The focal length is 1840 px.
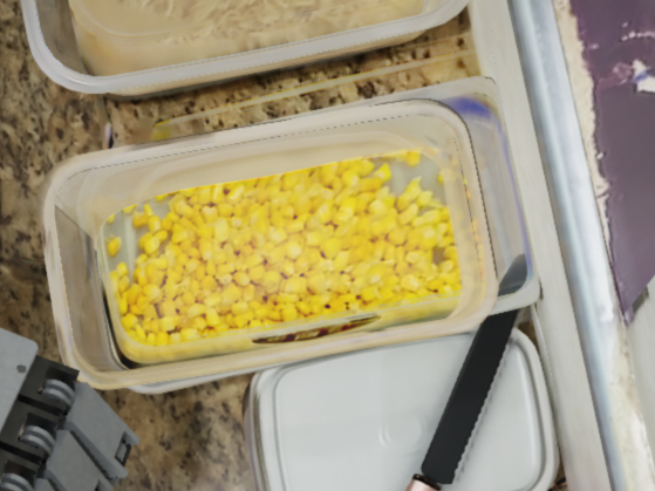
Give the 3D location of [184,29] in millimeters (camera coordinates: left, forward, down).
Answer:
(105, 1358, -159)

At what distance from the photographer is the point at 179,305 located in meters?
1.230

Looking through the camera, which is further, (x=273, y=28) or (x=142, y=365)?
(x=273, y=28)

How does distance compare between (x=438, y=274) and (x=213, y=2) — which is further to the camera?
(x=213, y=2)

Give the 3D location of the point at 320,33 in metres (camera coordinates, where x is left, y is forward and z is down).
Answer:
(0.005, 1.362, -0.157)

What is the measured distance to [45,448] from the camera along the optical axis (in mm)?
1011

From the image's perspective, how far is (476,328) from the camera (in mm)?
1288

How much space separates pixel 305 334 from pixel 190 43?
0.258m

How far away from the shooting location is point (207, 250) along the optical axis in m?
1.229

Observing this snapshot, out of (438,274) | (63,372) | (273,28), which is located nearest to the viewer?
(63,372)

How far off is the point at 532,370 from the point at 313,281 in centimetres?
17.5

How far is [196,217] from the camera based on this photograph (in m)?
1.237

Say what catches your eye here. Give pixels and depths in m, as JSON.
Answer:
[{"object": "black serrated knife", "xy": [451, 428], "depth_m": 1.271}]

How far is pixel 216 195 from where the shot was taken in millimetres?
1236

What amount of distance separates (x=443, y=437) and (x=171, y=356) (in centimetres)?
19.6

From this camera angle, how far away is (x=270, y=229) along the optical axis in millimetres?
1225

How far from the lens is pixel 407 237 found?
4.032 ft

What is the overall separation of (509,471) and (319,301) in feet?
0.604
